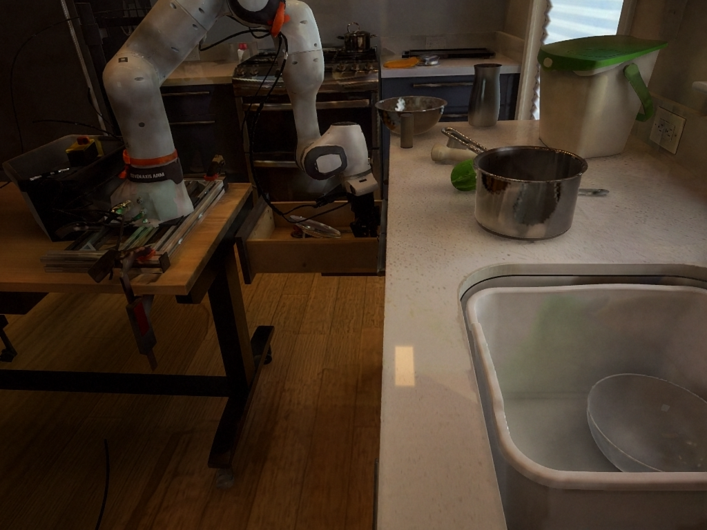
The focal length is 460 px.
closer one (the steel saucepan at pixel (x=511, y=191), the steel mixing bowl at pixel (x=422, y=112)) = the steel saucepan
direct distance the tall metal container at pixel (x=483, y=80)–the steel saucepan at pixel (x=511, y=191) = 692 mm
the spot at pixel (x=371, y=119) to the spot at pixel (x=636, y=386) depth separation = 1736 mm
